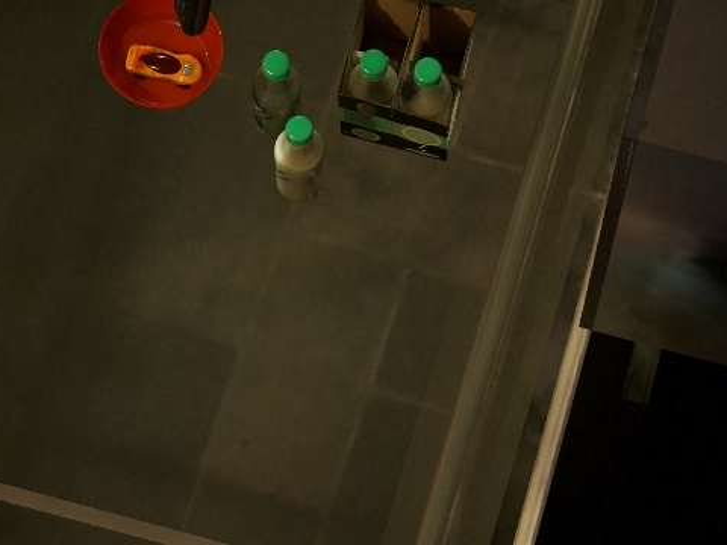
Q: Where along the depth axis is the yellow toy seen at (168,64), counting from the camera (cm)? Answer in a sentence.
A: Looking through the camera, the yellow toy seen at (168,64) is about 335 cm away.
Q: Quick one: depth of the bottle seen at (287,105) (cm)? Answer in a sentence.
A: The z-distance from the camera to the bottle seen at (287,105) is 326 cm.
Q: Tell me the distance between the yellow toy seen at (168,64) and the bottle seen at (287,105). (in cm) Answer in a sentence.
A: Between the yellow toy seen at (168,64) and the bottle seen at (287,105), the distance is 16 cm.
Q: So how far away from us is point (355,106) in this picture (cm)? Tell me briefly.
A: Measured from the camera, point (355,106) is 327 cm away.
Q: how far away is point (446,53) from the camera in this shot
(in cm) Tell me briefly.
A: The scene depth at point (446,53) is 338 cm.
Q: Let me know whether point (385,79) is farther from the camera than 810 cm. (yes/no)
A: No
